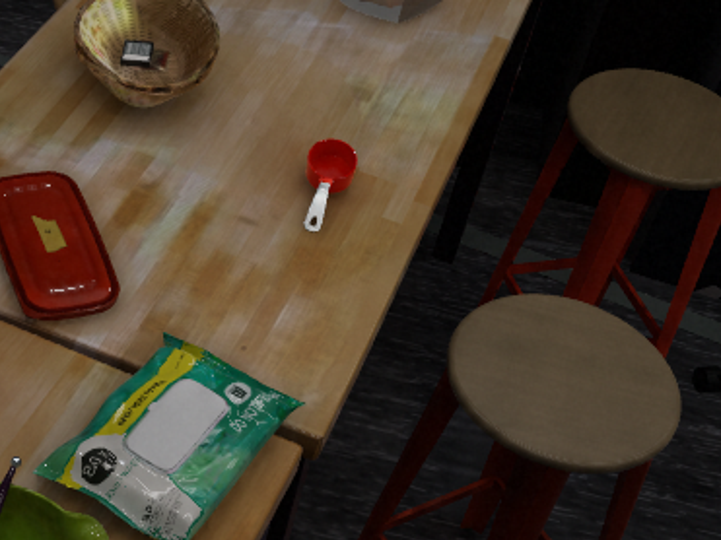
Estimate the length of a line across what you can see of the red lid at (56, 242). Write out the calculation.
True span ≈ 11.9 cm
Opposite edges: (4, 262), (97, 227)
Span in pixels = √((97 − 4)² + (262 − 227)²) = 99 px
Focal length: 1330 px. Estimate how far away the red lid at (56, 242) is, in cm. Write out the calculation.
Depth = focal length × true span / span in pixels = 1330 × 11.9 / 99 = 159.9 cm
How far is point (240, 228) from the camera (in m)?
1.597
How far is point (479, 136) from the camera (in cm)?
279.9
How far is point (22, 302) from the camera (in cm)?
146.2
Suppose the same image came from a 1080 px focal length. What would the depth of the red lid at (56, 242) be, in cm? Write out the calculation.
Depth = focal length × true span / span in pixels = 1080 × 11.9 / 99 = 129.8 cm
